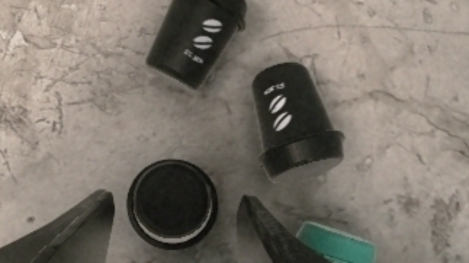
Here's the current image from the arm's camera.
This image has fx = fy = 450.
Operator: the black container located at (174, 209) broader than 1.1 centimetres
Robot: Yes.
